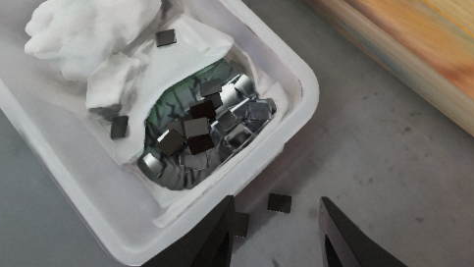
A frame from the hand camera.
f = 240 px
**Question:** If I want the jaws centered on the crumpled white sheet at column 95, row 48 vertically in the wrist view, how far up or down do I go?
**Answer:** up by 4.9 centimetres

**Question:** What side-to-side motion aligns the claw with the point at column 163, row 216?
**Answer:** left by 8.2 centimetres

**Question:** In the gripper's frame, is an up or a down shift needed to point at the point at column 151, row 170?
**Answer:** down

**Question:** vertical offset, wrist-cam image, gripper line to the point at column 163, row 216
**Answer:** down by 5.8 centimetres

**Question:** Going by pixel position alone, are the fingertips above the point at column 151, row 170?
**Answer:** no

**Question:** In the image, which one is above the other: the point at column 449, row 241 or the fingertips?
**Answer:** the fingertips

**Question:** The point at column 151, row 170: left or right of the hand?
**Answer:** left

